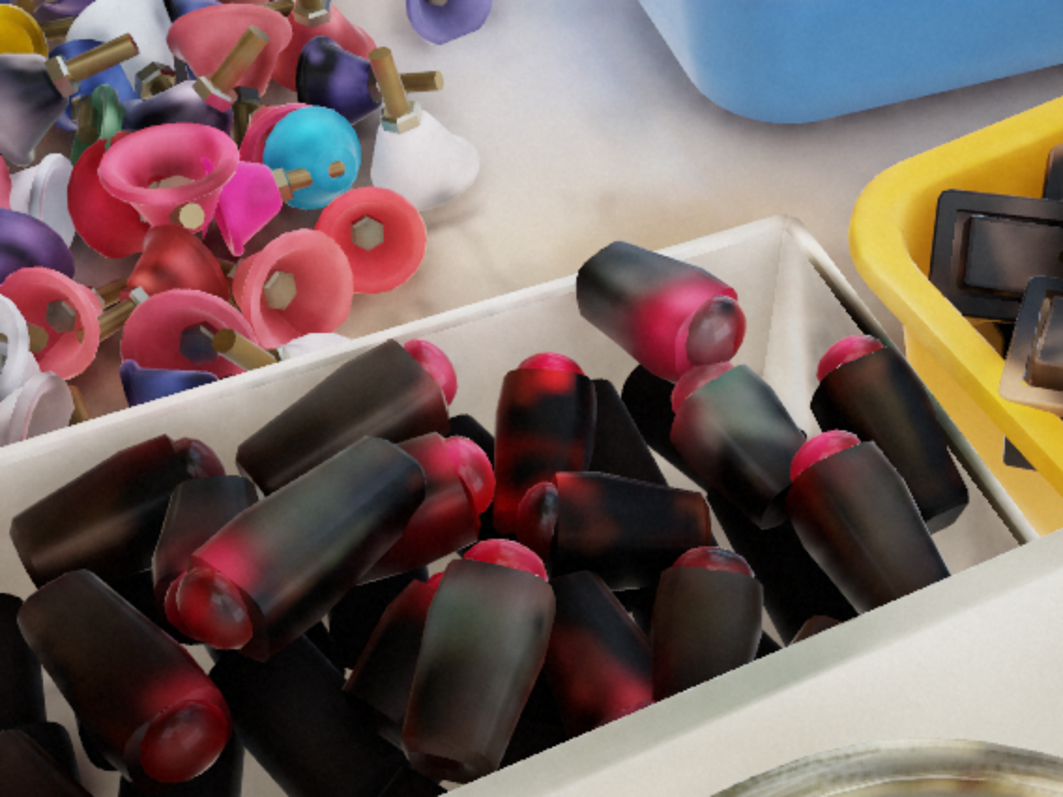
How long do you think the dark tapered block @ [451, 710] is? 3.4 cm
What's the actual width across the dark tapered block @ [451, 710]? 1.7 cm
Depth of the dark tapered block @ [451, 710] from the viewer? 23.3 cm
